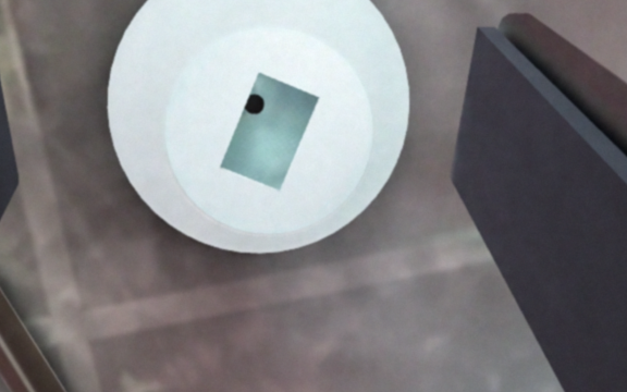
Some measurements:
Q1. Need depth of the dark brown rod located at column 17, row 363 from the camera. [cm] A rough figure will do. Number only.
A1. 13

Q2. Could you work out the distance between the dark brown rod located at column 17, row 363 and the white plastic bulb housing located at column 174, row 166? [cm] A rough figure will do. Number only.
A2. 7

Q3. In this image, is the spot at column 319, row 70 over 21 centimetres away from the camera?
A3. No

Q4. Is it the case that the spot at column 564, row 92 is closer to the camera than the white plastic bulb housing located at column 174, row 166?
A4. Yes

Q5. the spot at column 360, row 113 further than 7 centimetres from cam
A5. Yes

